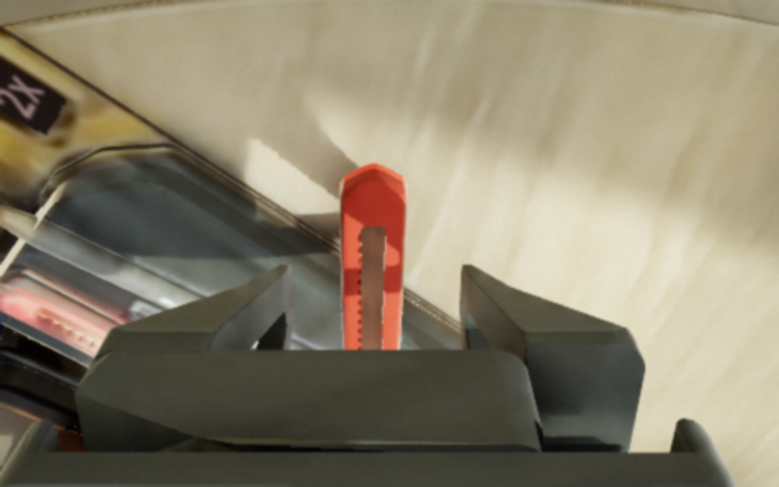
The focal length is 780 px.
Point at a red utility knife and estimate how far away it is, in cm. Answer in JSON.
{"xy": [382, 206], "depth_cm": 19.4}
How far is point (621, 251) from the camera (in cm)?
23.3
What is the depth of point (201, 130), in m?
0.203
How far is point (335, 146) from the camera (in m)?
0.206
